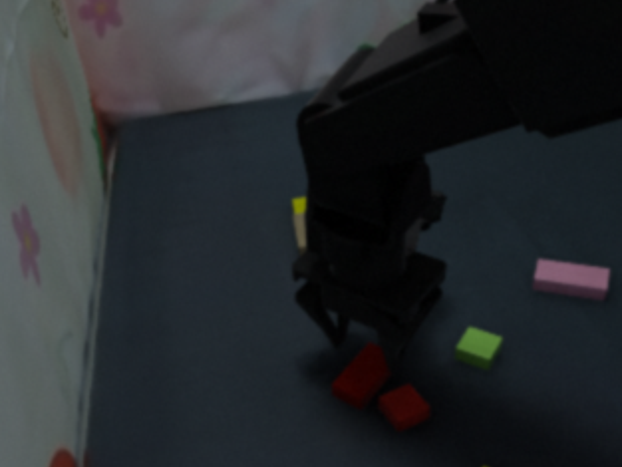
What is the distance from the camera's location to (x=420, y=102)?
405mm

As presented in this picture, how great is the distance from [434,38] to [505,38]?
5.4 centimetres

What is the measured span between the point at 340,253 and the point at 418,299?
0.066 metres

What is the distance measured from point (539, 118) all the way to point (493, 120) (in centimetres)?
3.0

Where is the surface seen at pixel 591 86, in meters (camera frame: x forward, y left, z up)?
(0.338, -0.116, 0.060)

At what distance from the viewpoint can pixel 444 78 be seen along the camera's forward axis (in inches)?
15.19

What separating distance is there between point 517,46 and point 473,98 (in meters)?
0.043

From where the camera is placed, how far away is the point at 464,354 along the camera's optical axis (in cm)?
66.4

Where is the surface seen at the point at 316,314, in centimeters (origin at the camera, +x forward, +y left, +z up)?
(60.3, -0.6, -6.7)

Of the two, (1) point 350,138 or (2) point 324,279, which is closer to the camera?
(1) point 350,138

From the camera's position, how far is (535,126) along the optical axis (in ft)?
1.200

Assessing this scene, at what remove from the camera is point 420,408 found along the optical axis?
2.007 feet

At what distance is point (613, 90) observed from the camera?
0.333 m

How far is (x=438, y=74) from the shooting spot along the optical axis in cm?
38.6

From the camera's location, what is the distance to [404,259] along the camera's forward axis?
566 millimetres

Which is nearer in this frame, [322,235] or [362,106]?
[362,106]

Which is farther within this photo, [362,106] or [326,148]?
[326,148]

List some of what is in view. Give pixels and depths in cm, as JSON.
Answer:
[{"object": "red rectangular block", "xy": [354, 382], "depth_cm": 63.7}, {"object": "pink block", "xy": [573, 283], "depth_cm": 72.1}, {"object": "small green block", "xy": [475, 354], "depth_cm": 65.7}, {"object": "small red block", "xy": [400, 406], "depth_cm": 61.4}]
